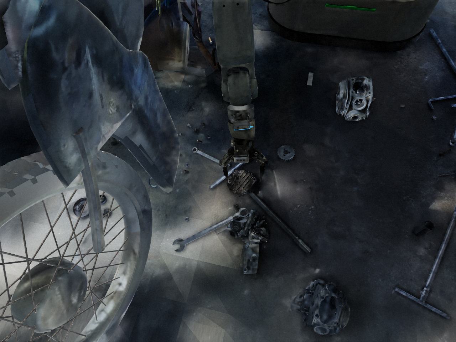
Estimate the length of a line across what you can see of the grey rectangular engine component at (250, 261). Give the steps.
Physical span: about 8.2 cm
Opposite edges: (249, 273), (252, 244)
Span in the image = sqrt((252 - 249)^2 + (273 - 244)^2) = 29 px
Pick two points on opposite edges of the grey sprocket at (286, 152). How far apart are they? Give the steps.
Physical span: about 6.3 cm
Opposite edges: (276, 150), (295, 154)
Span in the image = sqrt((295 - 276)^2 + (154 - 150)^2) = 19 px
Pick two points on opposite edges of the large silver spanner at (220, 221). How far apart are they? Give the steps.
Physical span: about 22.4 cm
Opposite edges: (179, 244), (246, 208)
Span in the image = sqrt((246 - 179)^2 + (244 - 208)^2) = 76 px
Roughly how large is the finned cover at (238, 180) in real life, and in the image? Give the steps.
Physical span: about 7.7 cm
Opposite edges: (230, 175), (250, 188)
Span in the image = sqrt((250 - 230)^2 + (188 - 175)^2) = 24 px
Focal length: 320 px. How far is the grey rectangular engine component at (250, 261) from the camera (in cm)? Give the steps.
Depth = focal length * physical span / span in the image = 320 * 8.2 / 29 = 90.5 cm
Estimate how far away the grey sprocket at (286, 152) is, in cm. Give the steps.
Depth = focal length * physical span / span in the image = 320 * 6.3 / 19 = 106.1 cm
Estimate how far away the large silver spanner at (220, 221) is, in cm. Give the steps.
Depth = focal length * physical span / span in the image = 320 * 22.4 / 76 = 94.3 cm
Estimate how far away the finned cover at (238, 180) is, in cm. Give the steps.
Depth = focal length * physical span / span in the image = 320 * 7.7 / 24 = 102.7 cm
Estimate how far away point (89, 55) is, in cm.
40.9
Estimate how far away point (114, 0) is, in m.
0.492
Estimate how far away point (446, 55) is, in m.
1.211
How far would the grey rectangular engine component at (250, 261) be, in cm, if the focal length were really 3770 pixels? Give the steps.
Depth = focal length * physical span / span in the image = 3770 * 8.2 / 29 = 1066.0 cm
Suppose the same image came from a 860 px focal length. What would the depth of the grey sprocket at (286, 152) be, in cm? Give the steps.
Depth = focal length * physical span / span in the image = 860 * 6.3 / 19 = 285.2 cm
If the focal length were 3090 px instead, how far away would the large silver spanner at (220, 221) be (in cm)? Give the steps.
Depth = focal length * physical span / span in the image = 3090 * 22.4 / 76 = 910.7 cm
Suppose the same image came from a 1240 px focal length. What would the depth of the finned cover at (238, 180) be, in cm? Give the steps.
Depth = focal length * physical span / span in the image = 1240 * 7.7 / 24 = 397.8 cm
